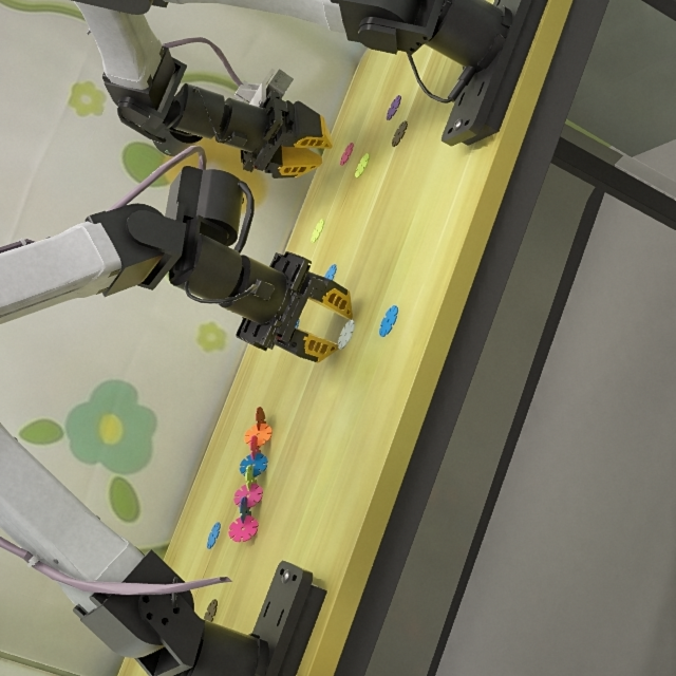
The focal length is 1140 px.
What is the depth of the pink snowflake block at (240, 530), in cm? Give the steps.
Actual span ≈ 3.3 cm
Edge pixels: (232, 539), (254, 517)
Apparent span = sqrt((254 - 232)^2 + (539 - 517)^2) = 31 px
Depth = focal length * actual span / apparent span = 1140 * 3.3 / 31 = 121.4 cm
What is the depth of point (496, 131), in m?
1.049
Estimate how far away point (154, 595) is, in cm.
92.4
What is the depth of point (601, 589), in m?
1.901
